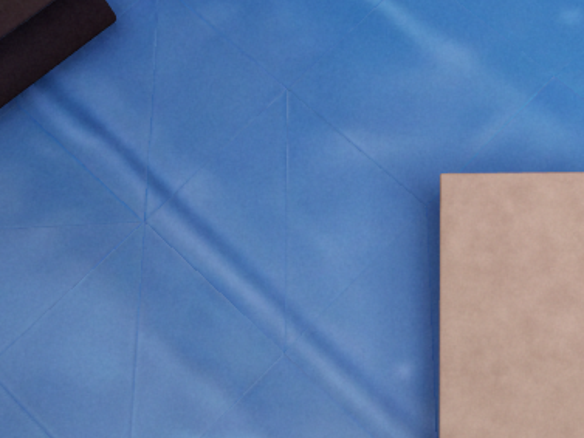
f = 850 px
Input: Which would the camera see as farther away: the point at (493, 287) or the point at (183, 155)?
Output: The point at (183, 155)
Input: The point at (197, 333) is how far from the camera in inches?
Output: 8.3 inches
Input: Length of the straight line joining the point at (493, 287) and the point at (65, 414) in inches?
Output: 4.1 inches
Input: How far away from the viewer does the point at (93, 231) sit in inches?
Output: 8.9 inches
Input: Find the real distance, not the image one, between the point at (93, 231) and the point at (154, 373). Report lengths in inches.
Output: 1.6 inches
